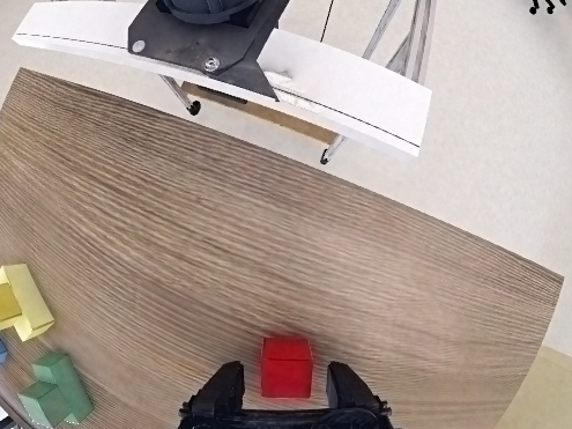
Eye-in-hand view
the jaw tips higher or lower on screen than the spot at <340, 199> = lower
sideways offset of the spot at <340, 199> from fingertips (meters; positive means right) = 0.034
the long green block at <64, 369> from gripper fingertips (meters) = 0.188
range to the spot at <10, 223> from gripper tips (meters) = 0.270
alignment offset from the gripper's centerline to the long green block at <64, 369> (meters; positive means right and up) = -0.184, -0.037
